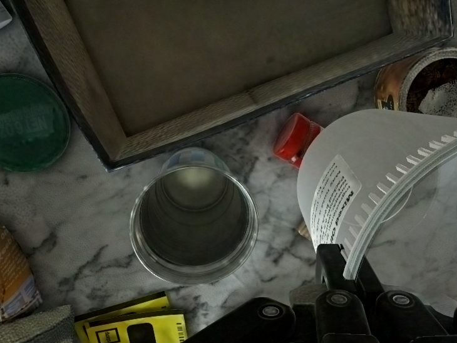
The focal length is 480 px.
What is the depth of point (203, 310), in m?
0.525
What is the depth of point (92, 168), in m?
0.459
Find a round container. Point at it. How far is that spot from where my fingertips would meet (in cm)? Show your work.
Where the fingertips would meet: pixel (334, 267), depth: about 17.0 cm
Round container: pixel (191, 247), depth: about 41.7 cm
Forward = object depth - fingertip depth = 41.7 - 17.0 = 24.7 cm
Right of the fingertips: about -8.3 cm
Down from the fingertips: about 1.7 cm
Total distance = sqrt(forward^2 + right^2 + down^2) = sqrt(24.7^2 + (-8.3)^2 + 1.7^2) = 26.1 cm
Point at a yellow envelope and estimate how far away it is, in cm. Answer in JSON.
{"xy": [151, 304], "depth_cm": 51.3}
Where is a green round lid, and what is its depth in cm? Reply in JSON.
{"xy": [18, 131], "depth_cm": 43.4}
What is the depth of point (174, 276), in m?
0.380
